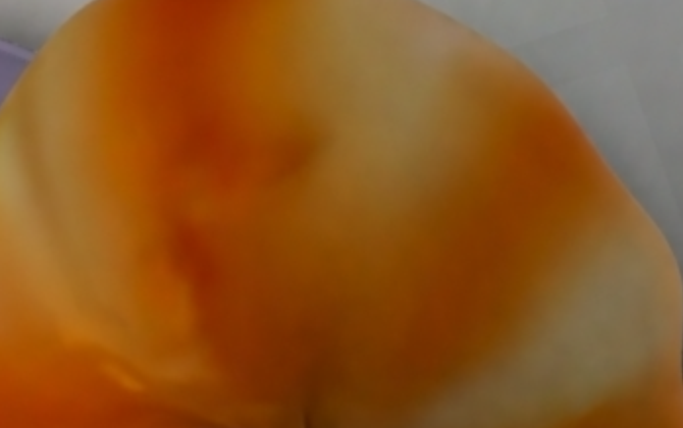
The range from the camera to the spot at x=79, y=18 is 10.2 cm.
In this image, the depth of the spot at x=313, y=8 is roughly 9.5 cm.
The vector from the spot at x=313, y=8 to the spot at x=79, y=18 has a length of 2.7 cm.
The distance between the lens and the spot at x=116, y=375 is 9.7 cm.
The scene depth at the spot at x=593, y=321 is 9.1 cm.
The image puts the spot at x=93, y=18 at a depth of 9.9 cm.
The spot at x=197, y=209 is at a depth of 8.7 cm.
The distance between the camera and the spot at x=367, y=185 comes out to 9.2 cm.
